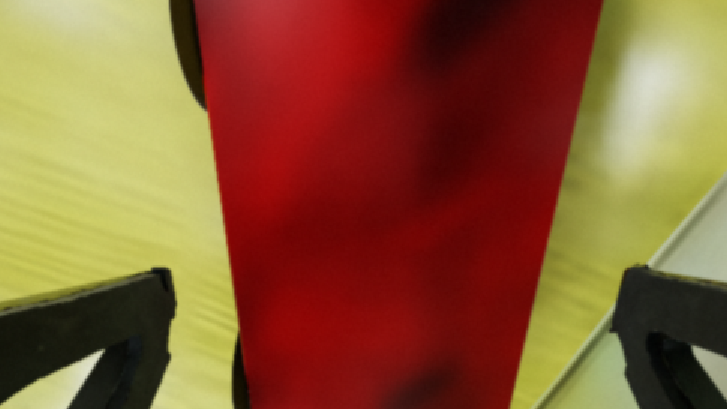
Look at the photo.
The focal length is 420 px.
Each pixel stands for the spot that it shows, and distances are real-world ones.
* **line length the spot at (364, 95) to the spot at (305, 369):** 3.0 inches.
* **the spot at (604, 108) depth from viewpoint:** 4.9 inches.
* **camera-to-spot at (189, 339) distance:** 6.3 inches.
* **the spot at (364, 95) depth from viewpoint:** 3.4 inches.
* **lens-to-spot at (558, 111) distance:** 3.5 inches.
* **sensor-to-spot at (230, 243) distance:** 4.0 inches.
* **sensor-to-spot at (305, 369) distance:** 4.6 inches.
